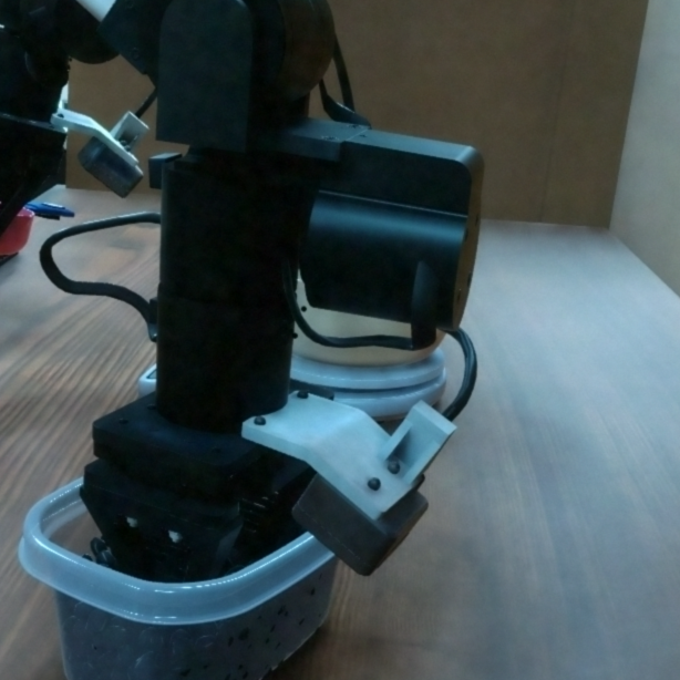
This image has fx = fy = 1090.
The clear plastic container at <120, 605> sits 413 millimeters from the camera.
Judging by eye, the spot at <50, 40> is 706 millimeters from the camera.
The distance between the lens and the spot at <619, 426> is 821 millimeters.
Between the spot at <11, 610> and the spot at <333, 285>, the object deeper in the scene is the spot at <11, 610>.
Between the spot at <536, 584> and the spot at <245, 389>, the one closer to the camera is the spot at <245, 389>.
Judging by eye, the spot at <321, 641> is 518 millimeters from the camera.
